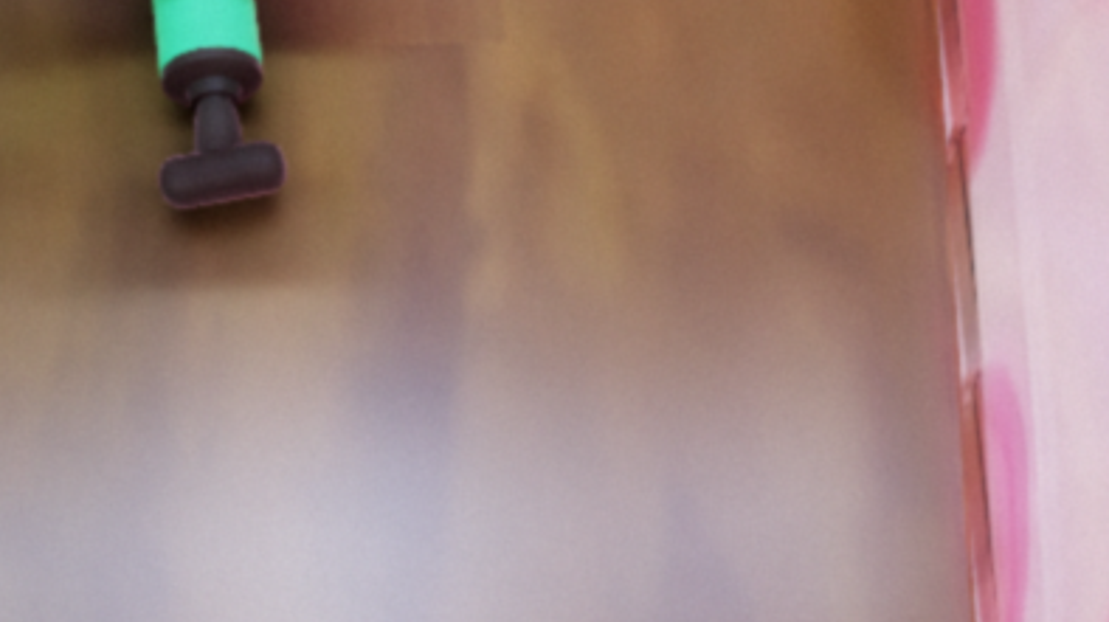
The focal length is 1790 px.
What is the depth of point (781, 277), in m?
0.534
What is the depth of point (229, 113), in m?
0.510
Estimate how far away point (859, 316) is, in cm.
53.2
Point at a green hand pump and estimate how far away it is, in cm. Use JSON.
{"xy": [189, 63], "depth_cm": 50.6}
